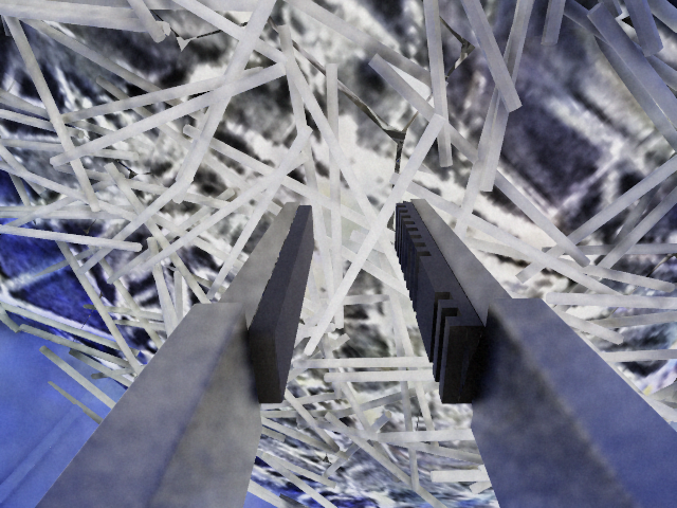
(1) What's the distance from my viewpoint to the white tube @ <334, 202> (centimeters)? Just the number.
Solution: 14.7
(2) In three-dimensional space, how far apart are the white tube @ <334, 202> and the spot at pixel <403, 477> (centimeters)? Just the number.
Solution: 16.3
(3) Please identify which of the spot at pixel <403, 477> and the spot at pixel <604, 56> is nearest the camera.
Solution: spot at pixel <604, 56>
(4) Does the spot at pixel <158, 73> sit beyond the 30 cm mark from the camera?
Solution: Nope
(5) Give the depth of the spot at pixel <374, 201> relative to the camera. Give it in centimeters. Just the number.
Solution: 16.5
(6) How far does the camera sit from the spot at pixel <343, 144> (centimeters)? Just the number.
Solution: 15.7
